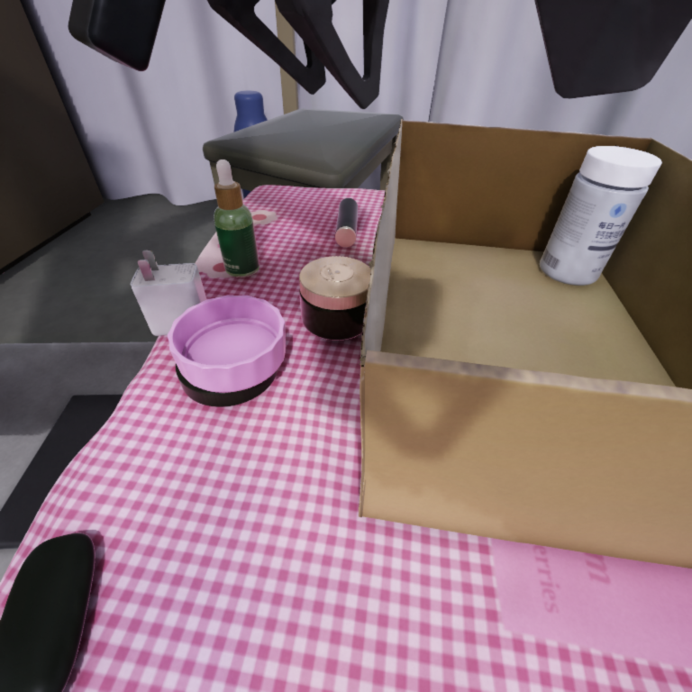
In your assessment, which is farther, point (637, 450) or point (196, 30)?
point (196, 30)

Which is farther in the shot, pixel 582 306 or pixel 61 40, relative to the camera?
pixel 61 40

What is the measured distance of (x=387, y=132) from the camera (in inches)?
34.49

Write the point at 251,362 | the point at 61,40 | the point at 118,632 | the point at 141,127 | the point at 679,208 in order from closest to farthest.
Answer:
the point at 118,632 → the point at 251,362 → the point at 679,208 → the point at 61,40 → the point at 141,127

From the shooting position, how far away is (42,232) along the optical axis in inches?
44.91

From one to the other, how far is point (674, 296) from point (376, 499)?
0.831ft

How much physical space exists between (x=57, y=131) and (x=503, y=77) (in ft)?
4.32

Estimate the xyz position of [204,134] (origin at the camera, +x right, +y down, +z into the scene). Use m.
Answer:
(-0.502, -0.747, 1.336)

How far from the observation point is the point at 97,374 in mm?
562

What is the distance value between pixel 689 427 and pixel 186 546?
7.73 inches

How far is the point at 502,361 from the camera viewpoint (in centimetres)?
26.1

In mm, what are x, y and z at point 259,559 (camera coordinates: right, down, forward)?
(-38, 95, 168)

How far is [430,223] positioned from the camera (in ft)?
1.23

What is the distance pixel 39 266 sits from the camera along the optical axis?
1130 millimetres

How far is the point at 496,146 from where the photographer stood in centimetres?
32.2

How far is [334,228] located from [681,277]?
0.30 meters

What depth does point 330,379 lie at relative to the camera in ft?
0.81
